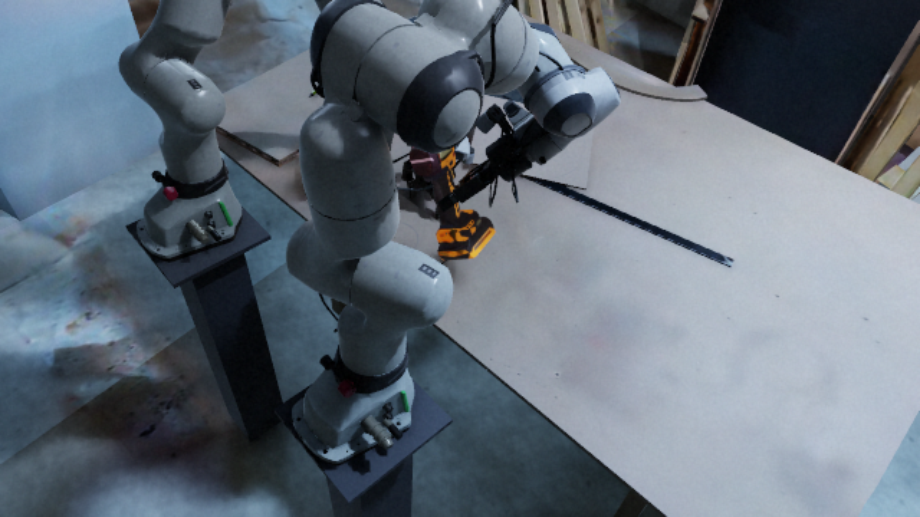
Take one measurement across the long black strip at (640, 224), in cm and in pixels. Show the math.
Physical size ≈ 52.7 cm
Edges: (533, 178), (732, 264)
Size in pixels = sqrt((732 - 533)^2 + (264 - 178)^2) = 217 px
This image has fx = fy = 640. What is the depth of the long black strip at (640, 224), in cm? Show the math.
Depth = focal length * physical size / size in pixels = 640 * 52.7 / 217 = 155.4 cm
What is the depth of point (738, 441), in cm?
120.7
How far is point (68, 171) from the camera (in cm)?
248.6
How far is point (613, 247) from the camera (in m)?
1.53
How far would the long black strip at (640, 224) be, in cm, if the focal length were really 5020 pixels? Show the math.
Depth = focal length * physical size / size in pixels = 5020 * 52.7 / 217 = 1219.1 cm
